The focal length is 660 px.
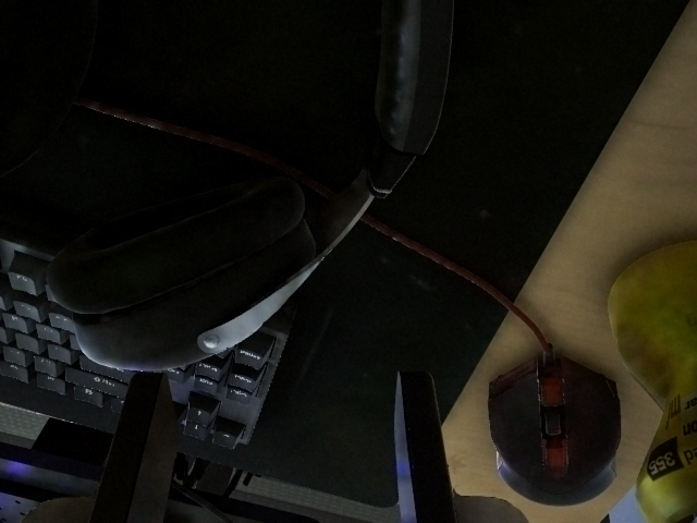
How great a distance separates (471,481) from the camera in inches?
17.69

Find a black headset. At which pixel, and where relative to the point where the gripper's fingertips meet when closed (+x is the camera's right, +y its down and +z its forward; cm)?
(146,304), offset (-6.1, -1.2, 9.8)

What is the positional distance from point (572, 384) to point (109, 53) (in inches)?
10.63

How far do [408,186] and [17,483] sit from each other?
56.0 cm

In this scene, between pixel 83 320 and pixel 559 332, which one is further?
pixel 559 332

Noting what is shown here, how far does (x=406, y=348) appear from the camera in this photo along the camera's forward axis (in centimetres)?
36.5

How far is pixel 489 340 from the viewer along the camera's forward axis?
0.350 m

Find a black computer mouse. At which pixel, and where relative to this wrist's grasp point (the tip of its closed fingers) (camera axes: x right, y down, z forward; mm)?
(560, 433), offset (125, 62, 211)

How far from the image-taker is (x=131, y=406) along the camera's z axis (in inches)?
4.84

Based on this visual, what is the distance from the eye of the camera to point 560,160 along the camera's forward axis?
0.895ft

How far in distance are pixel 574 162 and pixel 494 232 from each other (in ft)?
0.157

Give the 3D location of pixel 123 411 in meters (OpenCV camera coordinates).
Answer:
(-0.042, 0.028, 0.122)

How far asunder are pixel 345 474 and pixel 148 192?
0.252 meters

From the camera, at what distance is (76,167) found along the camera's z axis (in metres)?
0.318

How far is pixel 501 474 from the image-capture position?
0.396m

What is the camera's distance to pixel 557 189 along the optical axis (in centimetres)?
28.2

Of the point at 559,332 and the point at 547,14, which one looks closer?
the point at 547,14

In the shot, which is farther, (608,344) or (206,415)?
(206,415)

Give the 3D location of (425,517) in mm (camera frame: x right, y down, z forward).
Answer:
(12, 41, 107)
